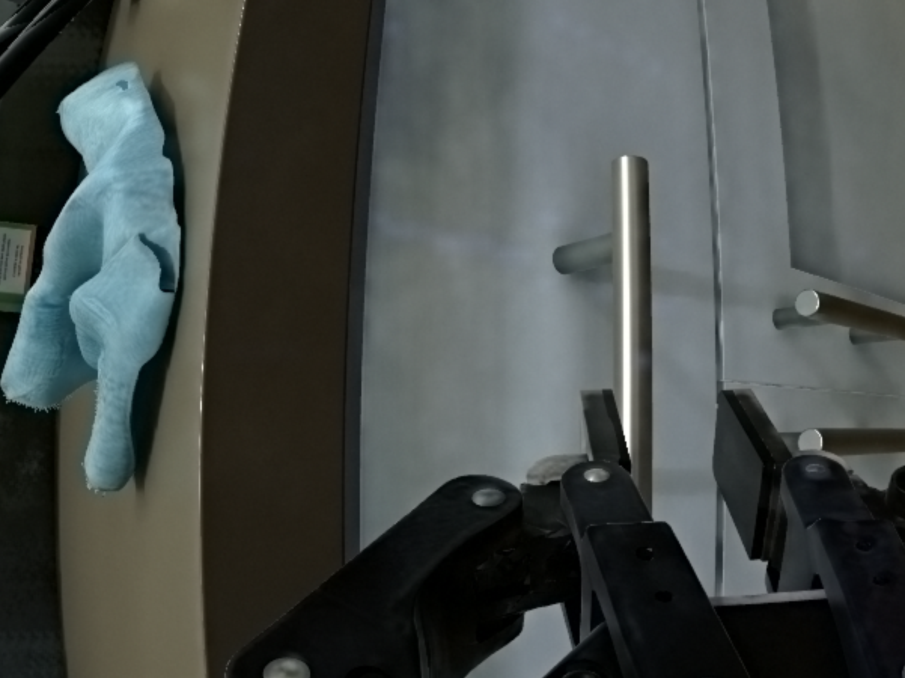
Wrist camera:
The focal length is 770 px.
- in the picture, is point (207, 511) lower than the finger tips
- Yes.
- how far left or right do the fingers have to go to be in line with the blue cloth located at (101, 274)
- Left by 15.4 cm.
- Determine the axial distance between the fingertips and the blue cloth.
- 4.1 cm.
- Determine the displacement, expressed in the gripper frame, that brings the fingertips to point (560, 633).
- Left by 2.0 cm, down by 9.6 cm, forward by 4.0 cm.
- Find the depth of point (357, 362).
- 21.0 cm.
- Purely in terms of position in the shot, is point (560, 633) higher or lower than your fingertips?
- Lower.
